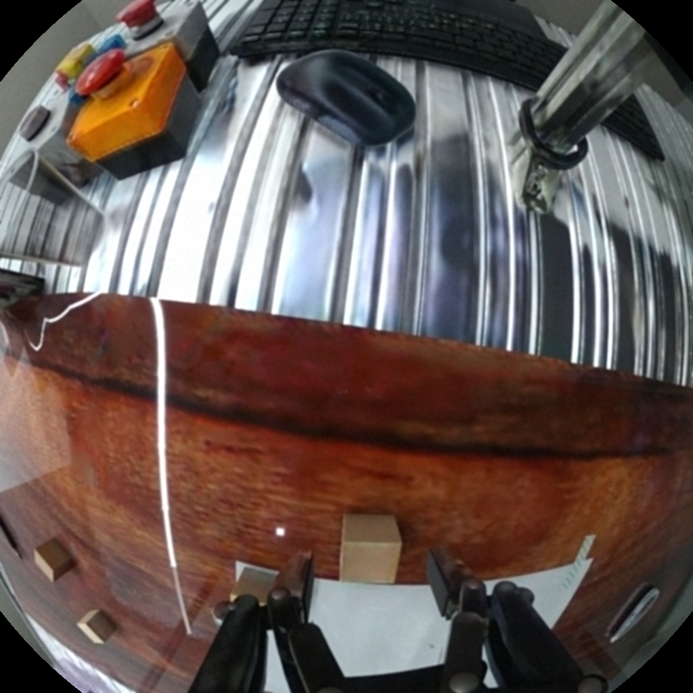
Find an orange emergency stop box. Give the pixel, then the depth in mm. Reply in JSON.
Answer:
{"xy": [124, 137], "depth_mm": 119}

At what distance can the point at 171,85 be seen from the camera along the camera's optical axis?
121 mm

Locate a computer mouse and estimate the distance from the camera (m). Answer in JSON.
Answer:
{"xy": [319, 93], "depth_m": 0.136}

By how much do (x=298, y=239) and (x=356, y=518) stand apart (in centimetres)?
16.1

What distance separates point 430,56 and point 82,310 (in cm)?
33.0

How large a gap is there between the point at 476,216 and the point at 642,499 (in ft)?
0.975

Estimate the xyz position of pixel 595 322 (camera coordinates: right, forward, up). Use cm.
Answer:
(17.5, 16.0, 1.7)

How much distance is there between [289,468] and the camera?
15.7 cm

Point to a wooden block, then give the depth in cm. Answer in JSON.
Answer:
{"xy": [365, 550], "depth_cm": 12.6}

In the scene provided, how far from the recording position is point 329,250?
161mm

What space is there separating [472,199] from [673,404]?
26.7 cm

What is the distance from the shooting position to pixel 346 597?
6.08 inches

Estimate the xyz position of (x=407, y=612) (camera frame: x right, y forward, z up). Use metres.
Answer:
(0.044, 0.154, -0.192)

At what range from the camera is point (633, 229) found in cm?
16.2

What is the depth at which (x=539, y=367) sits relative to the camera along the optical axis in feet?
0.519

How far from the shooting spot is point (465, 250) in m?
0.161

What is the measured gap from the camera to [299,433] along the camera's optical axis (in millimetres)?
158
